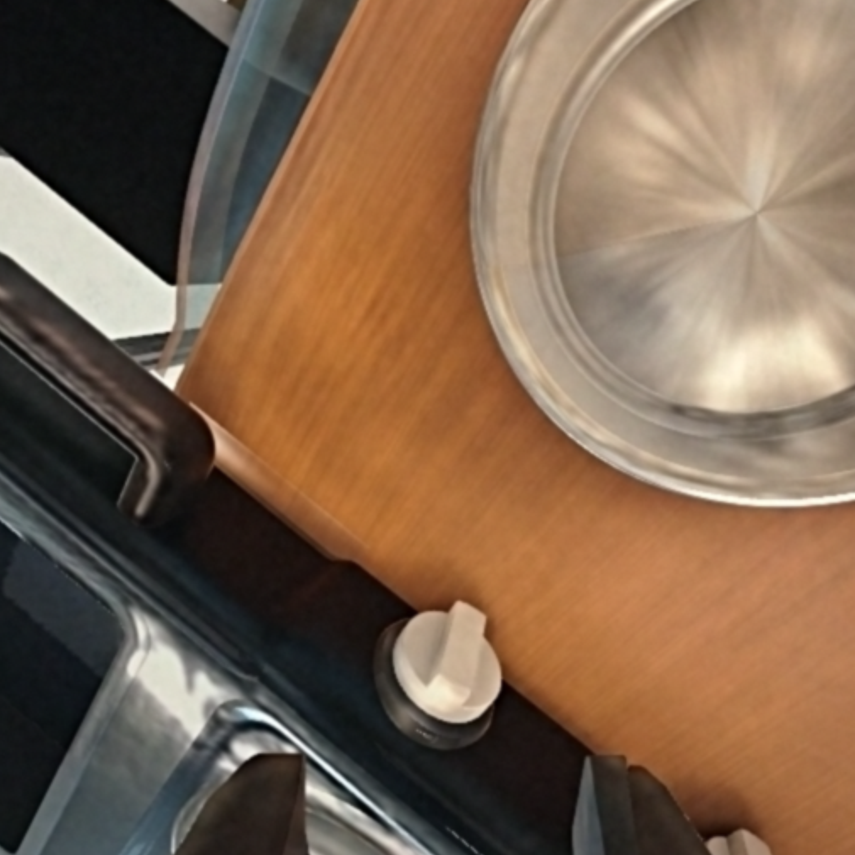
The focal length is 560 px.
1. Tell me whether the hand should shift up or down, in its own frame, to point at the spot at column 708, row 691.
down
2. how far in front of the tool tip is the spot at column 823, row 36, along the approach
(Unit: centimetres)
5.0
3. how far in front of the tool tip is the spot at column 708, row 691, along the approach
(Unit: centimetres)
4.8
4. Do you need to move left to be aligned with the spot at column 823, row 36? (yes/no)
No
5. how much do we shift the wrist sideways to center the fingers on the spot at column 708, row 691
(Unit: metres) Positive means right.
+0.065
